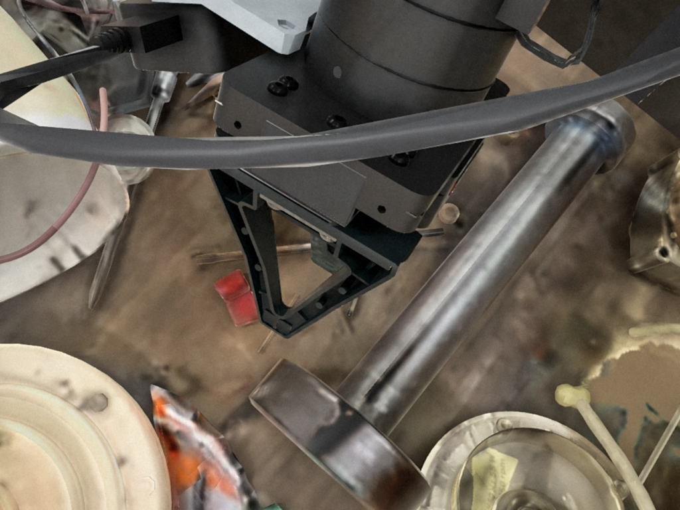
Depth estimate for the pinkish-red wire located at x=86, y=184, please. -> approx. 27.5cm
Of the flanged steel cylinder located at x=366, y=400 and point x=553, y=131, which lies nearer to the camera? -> the flanged steel cylinder located at x=366, y=400
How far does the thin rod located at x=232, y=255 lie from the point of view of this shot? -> approx. 36.4cm
